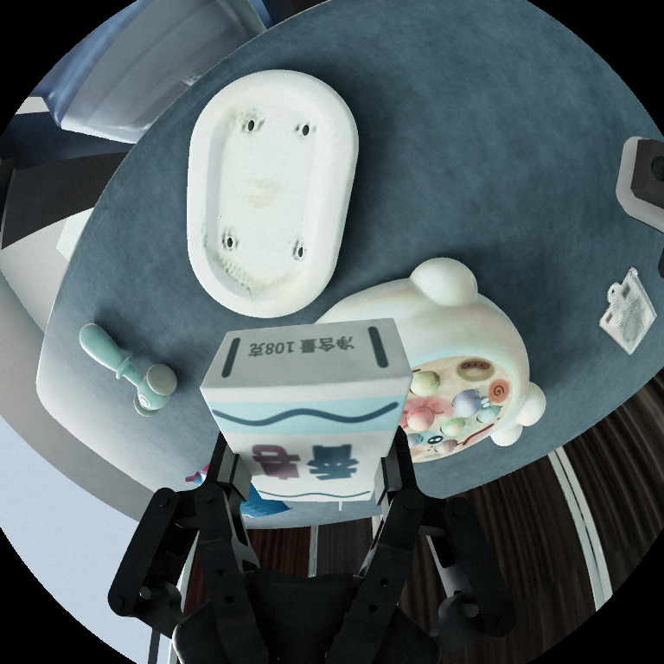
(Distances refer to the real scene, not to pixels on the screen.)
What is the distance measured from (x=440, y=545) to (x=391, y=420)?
0.062 meters

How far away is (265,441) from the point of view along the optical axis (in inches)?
3.41

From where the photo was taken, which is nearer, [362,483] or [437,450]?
[362,483]

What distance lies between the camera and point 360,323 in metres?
0.090

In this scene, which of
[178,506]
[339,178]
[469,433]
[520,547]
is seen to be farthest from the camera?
[520,547]

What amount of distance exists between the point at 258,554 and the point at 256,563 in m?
0.915

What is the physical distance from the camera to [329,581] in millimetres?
56

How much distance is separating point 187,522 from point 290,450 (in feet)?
0.177

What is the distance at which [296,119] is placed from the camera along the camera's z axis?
0.376 ft

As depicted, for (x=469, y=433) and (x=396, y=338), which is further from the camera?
(x=469, y=433)

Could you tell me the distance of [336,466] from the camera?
0.320 feet

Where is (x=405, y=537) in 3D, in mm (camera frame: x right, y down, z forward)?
(24, 67, 66)

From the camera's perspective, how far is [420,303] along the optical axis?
163mm

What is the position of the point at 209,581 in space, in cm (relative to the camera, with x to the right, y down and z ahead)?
(-3.6, 7.4, 4.7)

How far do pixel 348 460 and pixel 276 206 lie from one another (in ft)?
0.462

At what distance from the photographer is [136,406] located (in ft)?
0.761

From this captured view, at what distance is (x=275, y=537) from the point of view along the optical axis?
749mm
